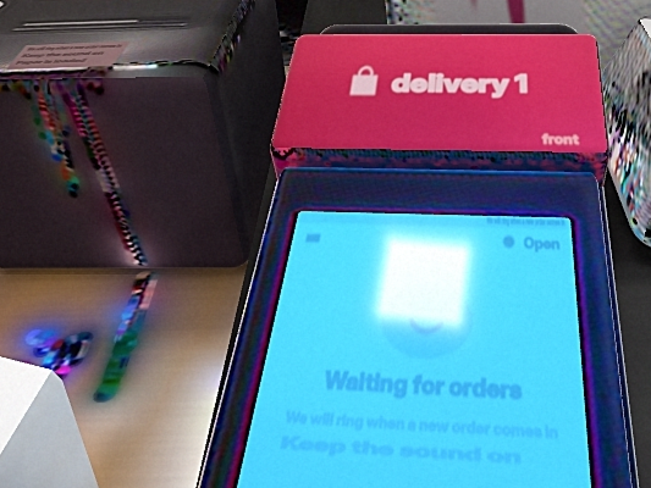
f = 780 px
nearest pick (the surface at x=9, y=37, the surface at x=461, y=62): the surface at x=461, y=62
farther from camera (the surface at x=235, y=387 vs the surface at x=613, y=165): the surface at x=613, y=165
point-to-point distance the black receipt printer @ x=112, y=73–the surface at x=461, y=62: 7 in
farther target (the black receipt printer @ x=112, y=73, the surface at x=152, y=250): the surface at x=152, y=250
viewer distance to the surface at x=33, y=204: 15 in
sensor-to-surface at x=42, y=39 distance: 14 in
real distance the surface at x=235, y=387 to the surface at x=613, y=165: 6 in
